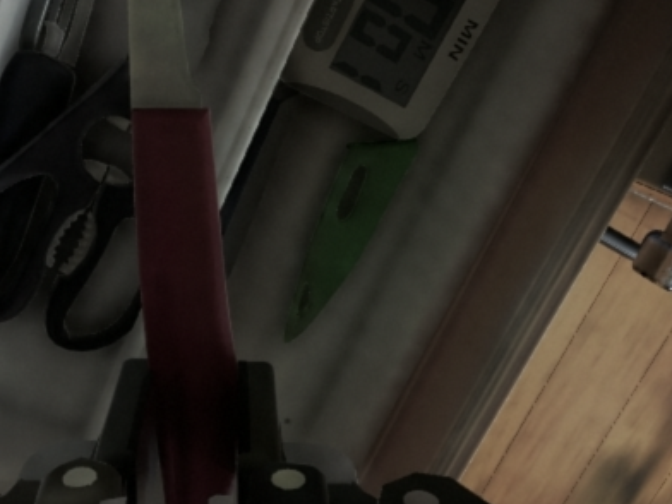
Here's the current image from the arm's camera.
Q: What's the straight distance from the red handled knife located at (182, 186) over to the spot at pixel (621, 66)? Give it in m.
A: About 0.189 m.
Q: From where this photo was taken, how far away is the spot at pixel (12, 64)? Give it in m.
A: Somewhere near 0.290 m.
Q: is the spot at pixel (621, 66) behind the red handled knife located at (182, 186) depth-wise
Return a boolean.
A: true
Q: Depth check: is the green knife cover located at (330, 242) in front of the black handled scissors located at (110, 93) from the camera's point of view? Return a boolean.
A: false
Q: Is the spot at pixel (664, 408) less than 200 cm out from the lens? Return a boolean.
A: true
